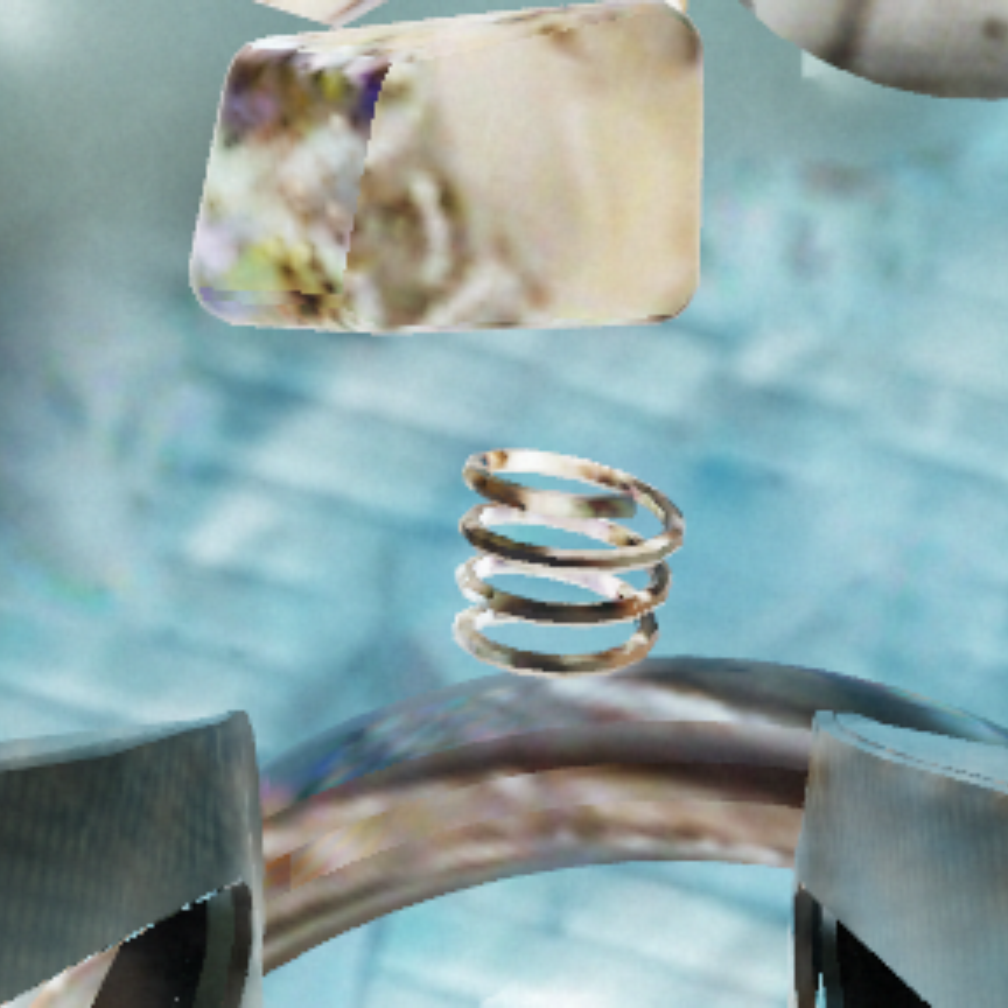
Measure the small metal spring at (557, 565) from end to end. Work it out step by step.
Real size ≈ 1.9 cm
Endpoints: (473, 558), (671, 576)
Size in pixels = √((671 − 473)² + (576 − 558)²) = 199 px
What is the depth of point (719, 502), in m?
0.16
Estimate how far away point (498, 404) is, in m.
0.15
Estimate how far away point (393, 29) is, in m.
0.11
